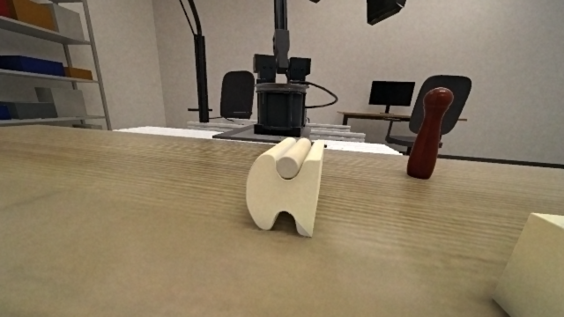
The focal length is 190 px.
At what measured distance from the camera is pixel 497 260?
7.2cm

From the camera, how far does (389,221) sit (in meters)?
0.09

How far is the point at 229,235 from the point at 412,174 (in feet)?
0.51

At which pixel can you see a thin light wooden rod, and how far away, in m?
[294,153], 0.077 m

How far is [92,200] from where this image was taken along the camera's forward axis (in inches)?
3.91

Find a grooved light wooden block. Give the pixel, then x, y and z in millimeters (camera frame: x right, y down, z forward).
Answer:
(260,180), at (-9, 9, 78)

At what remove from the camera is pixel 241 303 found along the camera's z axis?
0.05 m

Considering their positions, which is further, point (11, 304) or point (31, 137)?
point (31, 137)

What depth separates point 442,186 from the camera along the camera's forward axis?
0.472ft

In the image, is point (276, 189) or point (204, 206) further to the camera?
point (204, 206)

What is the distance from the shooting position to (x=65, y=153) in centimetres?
17.5

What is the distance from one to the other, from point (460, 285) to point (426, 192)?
0.08 m

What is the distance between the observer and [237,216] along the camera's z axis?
0.09 meters

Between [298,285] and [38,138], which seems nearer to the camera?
[298,285]

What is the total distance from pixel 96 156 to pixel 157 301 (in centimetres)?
18.6

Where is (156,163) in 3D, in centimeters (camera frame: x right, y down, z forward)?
(-10.8, 0.4, 16.2)

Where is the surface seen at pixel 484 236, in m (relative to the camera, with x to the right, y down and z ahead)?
(0.093, 0.036, 0.086)

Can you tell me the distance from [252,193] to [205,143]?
0.624 ft

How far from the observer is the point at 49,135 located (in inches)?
9.82
